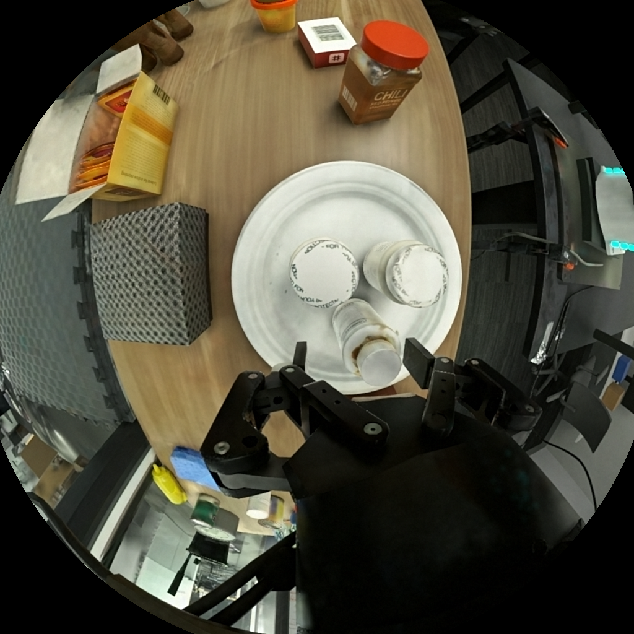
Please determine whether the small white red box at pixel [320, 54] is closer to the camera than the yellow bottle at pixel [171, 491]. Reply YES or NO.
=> YES.
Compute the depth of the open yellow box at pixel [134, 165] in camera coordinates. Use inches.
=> 5.0 in.
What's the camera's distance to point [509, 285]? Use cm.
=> 129.5 cm.
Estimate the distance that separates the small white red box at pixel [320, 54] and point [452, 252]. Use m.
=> 0.239 m.
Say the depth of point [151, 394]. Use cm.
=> 25.7 cm.
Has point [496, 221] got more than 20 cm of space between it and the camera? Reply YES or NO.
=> YES.
